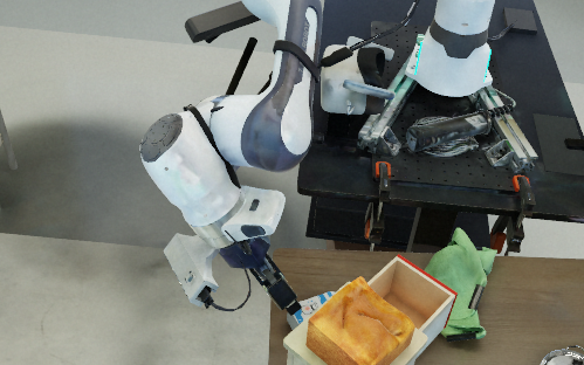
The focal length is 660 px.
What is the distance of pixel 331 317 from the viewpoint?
87.3 centimetres

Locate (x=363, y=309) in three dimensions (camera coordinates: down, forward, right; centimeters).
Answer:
(17.1, 88.7, 9.6)

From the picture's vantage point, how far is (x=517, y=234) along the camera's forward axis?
1218 mm

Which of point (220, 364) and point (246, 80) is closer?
point (220, 364)

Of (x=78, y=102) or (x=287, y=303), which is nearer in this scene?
(x=287, y=303)

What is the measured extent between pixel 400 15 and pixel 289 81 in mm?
996

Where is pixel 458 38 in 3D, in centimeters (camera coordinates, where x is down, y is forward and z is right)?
(-28.6, 130.2, 32.9)

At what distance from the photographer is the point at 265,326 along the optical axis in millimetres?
1915

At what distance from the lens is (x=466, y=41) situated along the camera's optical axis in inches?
51.36

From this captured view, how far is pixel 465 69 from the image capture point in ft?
4.42

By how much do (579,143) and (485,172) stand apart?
25.0cm

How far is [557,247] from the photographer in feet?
7.28

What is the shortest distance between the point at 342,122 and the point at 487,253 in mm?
385

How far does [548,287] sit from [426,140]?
35.2 cm

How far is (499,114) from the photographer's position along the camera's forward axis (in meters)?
1.33

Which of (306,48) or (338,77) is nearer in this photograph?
(306,48)

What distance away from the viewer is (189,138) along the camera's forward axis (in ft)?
2.69

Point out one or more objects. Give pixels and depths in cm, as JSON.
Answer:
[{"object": "orange block", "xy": [365, 352], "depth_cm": 83.9}]
